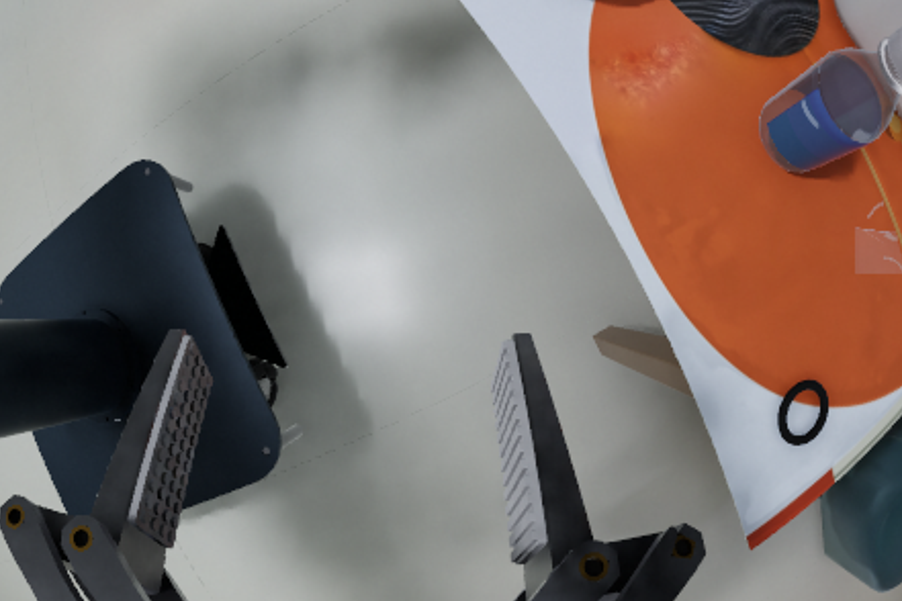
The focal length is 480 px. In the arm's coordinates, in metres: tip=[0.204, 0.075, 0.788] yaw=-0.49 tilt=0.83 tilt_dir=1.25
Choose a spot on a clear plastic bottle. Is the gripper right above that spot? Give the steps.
Clear plastic bottle: at (837, 113)
Going straight down, the gripper lands at: (462, 304)
Error right in the image ~ 0.239 m
Error up in the image ~ 0.100 m
Image right, in the arm's axes = (cos(yaw), sin(yaw)) = (cos(-0.49), sin(-0.49)) = (0.882, -0.471)
Image up, in the arm's axes = (-sin(yaw), cos(yaw)) = (0.471, 0.882)
Move = error right * image right + error up * image up = 0.239 * (0.882, -0.471) + 0.100 * (0.471, 0.882) = (0.258, -0.024) m
Target = tip + move = (0.204, 0.075) + (0.258, -0.024) = (0.462, 0.051) m
Length of the move = sqrt(0.258**2 + (-0.024)**2) = 0.259 m
Lined up (within 0.02 m)? 0.259 >= 0.02, so no
